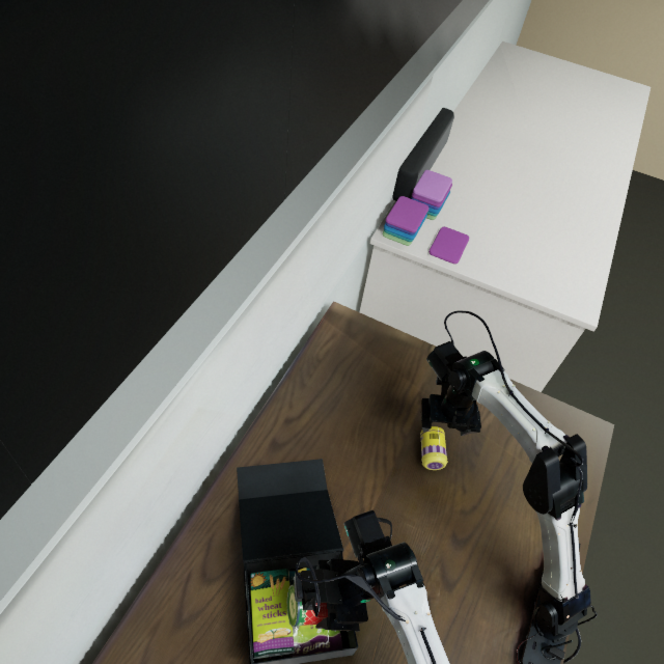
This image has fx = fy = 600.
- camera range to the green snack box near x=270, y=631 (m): 1.11
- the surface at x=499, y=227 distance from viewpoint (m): 2.00
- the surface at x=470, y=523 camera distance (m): 1.35
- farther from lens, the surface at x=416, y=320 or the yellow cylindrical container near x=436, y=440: surface at x=416, y=320
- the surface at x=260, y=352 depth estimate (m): 1.39
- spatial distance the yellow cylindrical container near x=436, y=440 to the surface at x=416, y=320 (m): 0.76
